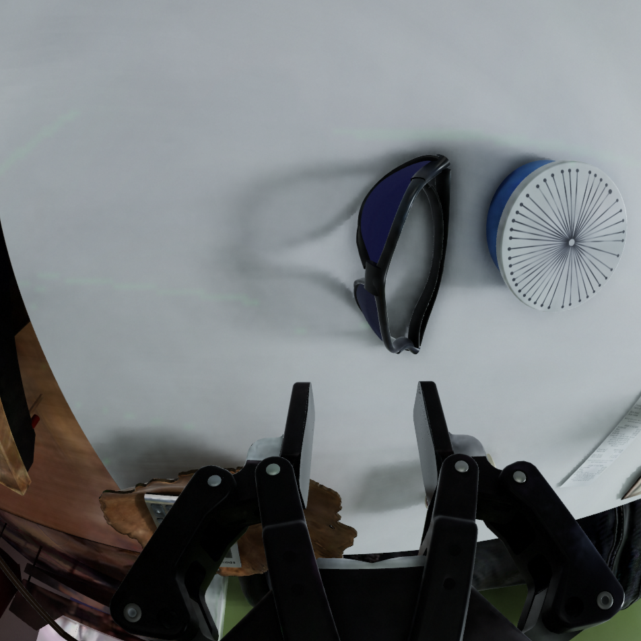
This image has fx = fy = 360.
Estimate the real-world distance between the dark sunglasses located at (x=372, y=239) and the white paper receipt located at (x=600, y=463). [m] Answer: 0.466
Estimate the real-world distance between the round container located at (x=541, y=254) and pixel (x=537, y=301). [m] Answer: 0.033
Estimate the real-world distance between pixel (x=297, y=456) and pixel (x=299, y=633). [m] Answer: 0.057
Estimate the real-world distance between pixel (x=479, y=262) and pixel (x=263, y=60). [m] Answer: 0.189
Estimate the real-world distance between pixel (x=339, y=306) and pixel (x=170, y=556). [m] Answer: 0.194
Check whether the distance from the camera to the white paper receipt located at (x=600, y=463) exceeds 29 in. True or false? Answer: False
